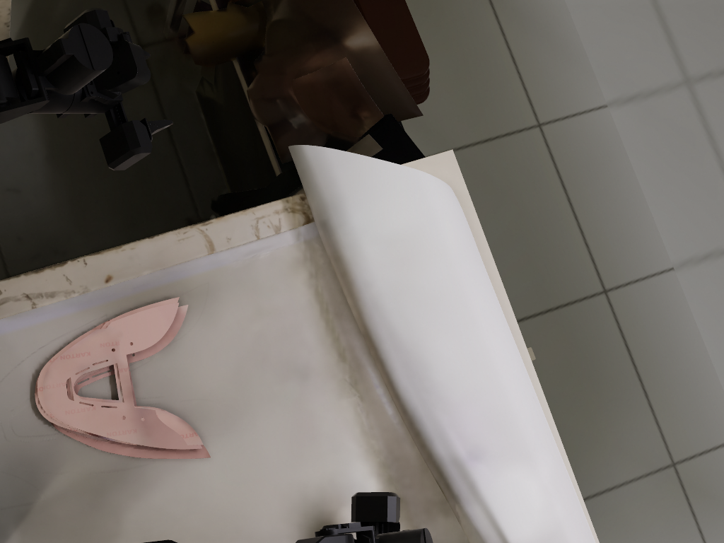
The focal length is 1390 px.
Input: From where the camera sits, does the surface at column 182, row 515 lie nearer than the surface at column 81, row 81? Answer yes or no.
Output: No.
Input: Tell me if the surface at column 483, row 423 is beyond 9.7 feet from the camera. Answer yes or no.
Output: No.
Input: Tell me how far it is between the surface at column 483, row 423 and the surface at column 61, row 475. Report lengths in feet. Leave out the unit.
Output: 1.9
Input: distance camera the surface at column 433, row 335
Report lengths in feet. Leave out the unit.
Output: 6.2
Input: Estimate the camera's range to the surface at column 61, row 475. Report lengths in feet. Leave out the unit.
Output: 6.1
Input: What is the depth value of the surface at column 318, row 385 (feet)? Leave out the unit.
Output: 6.4
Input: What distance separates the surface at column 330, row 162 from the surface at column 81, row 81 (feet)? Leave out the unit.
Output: 1.7
